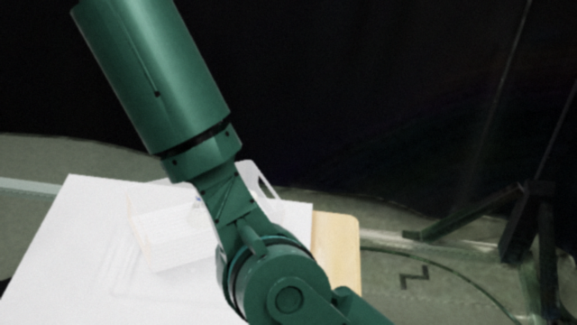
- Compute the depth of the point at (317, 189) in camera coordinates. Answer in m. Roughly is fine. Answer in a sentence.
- Along the camera's viewing axis, the point at (317, 189) is 2.4 m out.
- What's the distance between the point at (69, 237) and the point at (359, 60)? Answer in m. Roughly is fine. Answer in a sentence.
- The distance separating the point at (69, 237) and the point at (359, 60) is roughly 1.2 m.
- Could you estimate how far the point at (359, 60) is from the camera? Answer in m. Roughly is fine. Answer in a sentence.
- Relative to the camera, the point at (359, 60) sits at a depth of 2.1 m.
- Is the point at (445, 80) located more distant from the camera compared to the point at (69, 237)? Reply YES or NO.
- YES
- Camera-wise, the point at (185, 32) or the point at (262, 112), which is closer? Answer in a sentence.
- In the comparison between the point at (185, 32) and the point at (262, 112), the closer to the camera is the point at (185, 32).
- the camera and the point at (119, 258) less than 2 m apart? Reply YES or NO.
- YES
